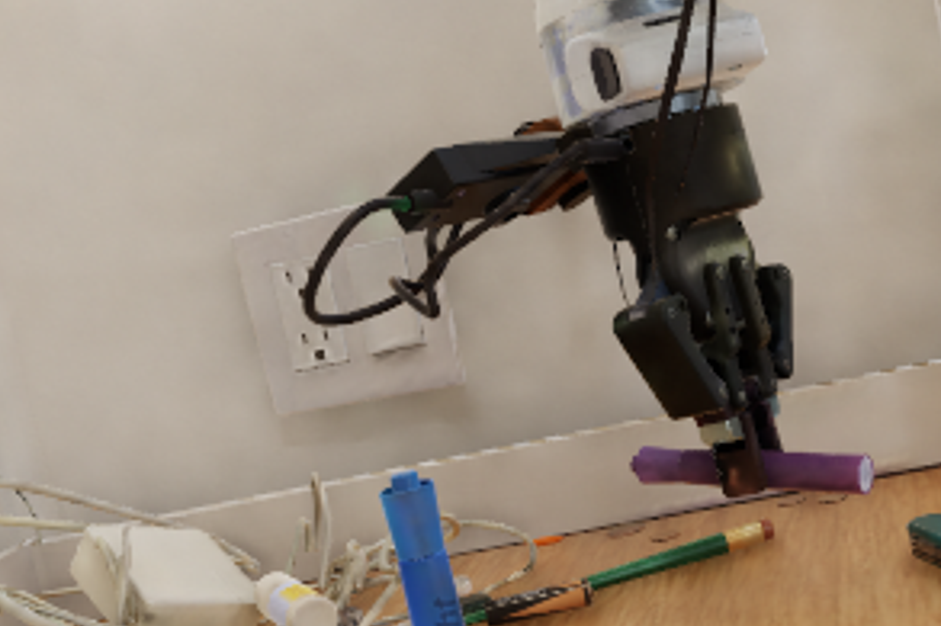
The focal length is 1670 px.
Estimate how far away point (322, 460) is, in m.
0.96
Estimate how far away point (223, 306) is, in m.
0.96
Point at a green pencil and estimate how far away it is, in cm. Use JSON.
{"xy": [637, 566], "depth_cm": 81.1}
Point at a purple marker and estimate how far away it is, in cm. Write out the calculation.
Pixel: (826, 473)
Edges: (764, 470), (872, 474)
Span in the image = √((872 − 764)² + (474 − 470)²) = 108 px
Actual span ≈ 4.9 cm
Distance = focal length × actual span ÷ span in the image = 1670 × 4.9 ÷ 108 = 75.8 cm
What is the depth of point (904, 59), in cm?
89.4
